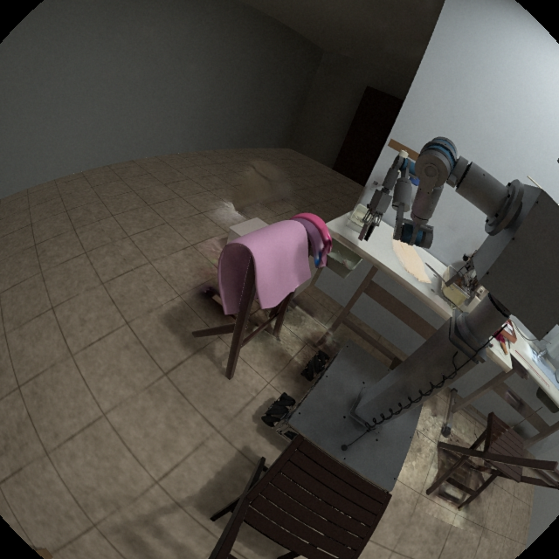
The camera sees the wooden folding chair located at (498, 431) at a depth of 33 in.
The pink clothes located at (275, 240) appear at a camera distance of 30 in.
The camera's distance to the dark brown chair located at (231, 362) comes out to 44 in.
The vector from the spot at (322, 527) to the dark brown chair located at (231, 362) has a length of 32 in.
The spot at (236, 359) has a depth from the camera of 44 in.
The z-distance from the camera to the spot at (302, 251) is 35 in.
